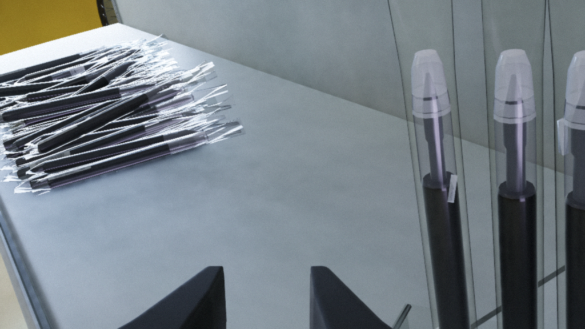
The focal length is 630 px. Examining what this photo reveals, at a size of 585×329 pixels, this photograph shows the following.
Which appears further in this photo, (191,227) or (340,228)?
(191,227)

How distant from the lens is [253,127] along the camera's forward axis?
0.500 metres

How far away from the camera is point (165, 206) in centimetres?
40.3

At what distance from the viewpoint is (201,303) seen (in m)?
0.086

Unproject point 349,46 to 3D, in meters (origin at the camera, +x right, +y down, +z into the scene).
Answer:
(0.044, -0.092, 0.491)

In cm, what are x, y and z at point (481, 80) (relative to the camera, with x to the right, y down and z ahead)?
(11.4, -5.1, 38.2)

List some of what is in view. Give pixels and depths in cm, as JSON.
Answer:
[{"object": "black pen", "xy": [455, 281], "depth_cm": 16.7}]

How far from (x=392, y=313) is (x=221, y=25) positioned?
48.6 centimetres

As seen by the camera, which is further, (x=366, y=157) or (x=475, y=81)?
(x=366, y=157)

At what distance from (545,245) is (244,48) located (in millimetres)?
432

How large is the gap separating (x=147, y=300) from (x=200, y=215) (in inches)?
3.15

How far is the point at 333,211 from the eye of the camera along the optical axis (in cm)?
35.9

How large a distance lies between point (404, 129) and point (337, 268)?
0.549ft

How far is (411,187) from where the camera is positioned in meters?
0.368

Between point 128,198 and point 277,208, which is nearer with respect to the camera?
point 277,208

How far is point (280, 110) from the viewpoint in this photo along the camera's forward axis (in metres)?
0.524

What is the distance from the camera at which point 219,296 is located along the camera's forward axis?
10.4 cm

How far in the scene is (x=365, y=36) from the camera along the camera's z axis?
46.7 cm
